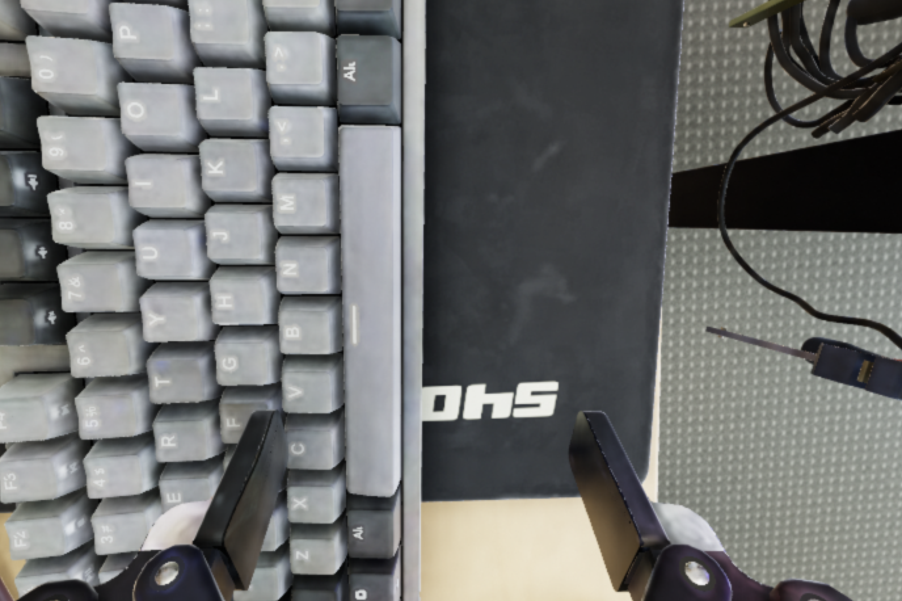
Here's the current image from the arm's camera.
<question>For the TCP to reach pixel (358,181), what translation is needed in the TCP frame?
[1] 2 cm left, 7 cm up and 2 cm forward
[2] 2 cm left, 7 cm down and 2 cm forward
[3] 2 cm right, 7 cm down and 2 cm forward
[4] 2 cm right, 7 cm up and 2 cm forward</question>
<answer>[1] 2 cm left, 7 cm up and 2 cm forward</answer>
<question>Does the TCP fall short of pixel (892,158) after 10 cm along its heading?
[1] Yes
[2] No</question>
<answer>[1] Yes</answer>
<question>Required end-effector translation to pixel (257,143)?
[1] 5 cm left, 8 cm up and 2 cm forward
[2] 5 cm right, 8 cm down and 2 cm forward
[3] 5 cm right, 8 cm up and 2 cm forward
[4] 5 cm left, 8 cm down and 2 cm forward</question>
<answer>[1] 5 cm left, 8 cm up and 2 cm forward</answer>
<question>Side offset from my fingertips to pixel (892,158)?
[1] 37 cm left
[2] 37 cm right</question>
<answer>[2] 37 cm right</answer>
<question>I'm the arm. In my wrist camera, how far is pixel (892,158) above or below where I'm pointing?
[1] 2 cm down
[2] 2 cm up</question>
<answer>[2] 2 cm up</answer>
